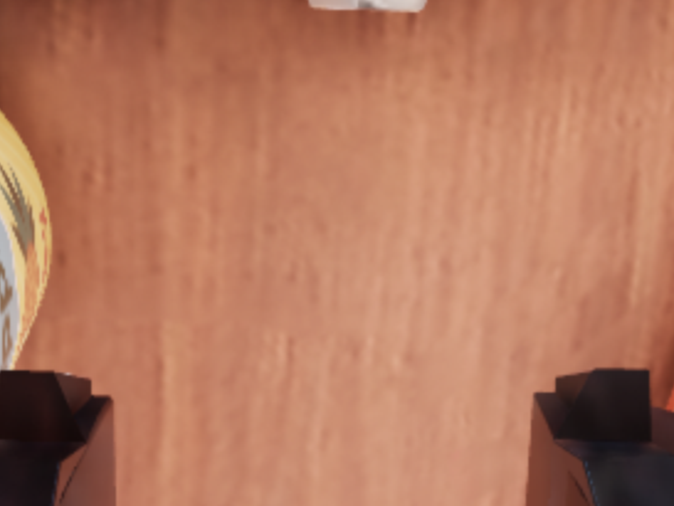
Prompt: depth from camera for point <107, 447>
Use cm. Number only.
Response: 7.6

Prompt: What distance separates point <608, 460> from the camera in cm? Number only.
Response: 6.3

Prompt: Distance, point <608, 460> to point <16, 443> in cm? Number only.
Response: 4.0

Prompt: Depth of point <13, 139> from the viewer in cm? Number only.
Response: 15.0

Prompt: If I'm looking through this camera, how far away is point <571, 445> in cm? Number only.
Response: 6.8

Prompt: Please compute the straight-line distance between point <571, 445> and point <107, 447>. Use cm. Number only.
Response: 3.4

